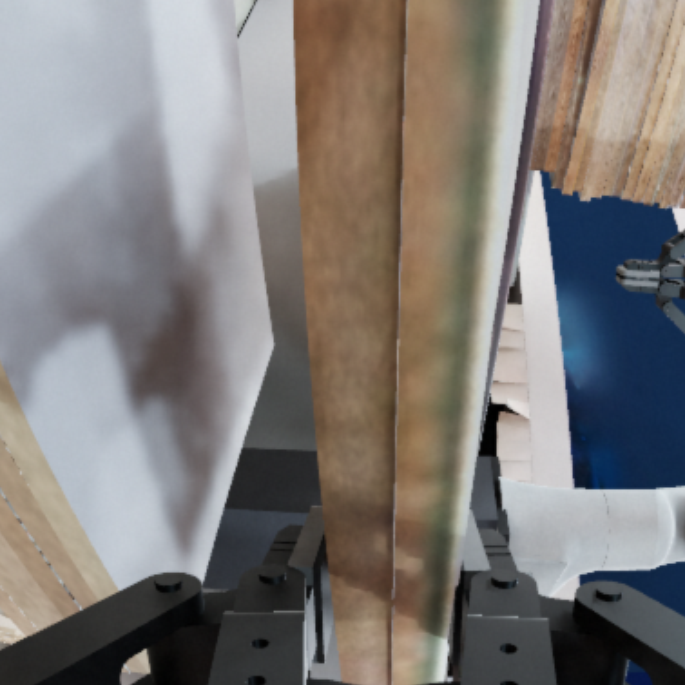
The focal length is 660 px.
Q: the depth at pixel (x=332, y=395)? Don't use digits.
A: four inches
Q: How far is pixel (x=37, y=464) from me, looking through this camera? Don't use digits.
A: seven inches
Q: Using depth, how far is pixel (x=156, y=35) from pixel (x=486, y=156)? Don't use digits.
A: eight inches
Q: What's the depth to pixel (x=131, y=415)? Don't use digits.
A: nine inches
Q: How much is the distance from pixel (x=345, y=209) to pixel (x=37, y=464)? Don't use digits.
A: five inches
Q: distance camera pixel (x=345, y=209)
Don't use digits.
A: three inches
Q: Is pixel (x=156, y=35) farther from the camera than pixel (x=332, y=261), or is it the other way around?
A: pixel (x=156, y=35)
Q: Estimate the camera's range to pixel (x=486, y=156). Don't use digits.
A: three inches
